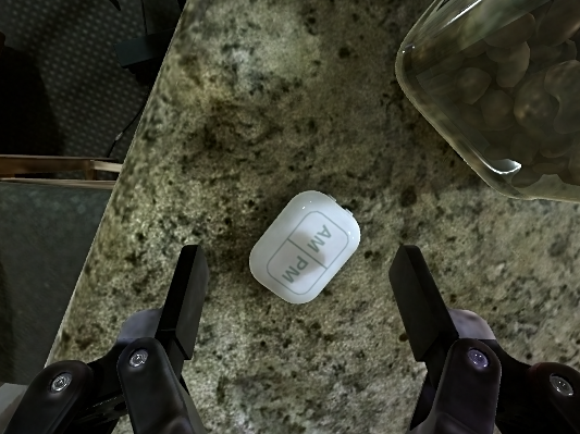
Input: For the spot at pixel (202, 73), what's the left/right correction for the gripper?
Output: Left by 2 inches
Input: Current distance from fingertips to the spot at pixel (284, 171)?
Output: Around 2 inches
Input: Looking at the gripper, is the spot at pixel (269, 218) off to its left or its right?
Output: Left
